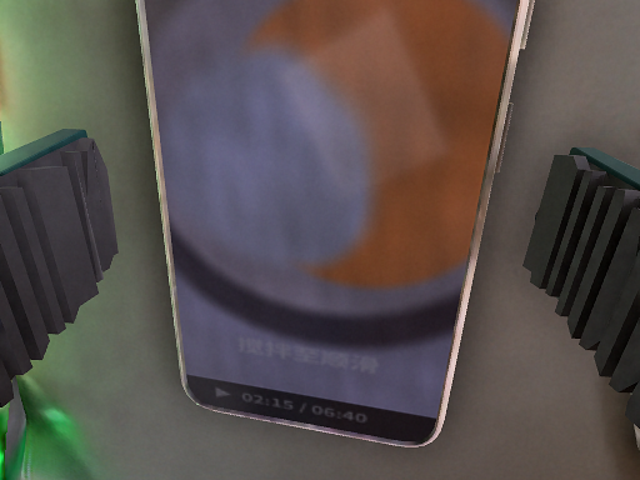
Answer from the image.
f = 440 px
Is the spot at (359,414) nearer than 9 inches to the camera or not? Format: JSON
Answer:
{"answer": true}
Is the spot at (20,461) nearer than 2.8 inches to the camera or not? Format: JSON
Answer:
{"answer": false}
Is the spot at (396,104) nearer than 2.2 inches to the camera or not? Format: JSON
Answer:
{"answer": false}
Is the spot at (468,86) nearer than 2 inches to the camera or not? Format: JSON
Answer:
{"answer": false}
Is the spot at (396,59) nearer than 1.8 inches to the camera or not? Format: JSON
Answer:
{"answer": false}
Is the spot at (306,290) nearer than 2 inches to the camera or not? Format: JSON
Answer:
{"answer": false}
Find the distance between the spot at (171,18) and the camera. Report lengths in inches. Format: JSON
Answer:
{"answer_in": 3.6}
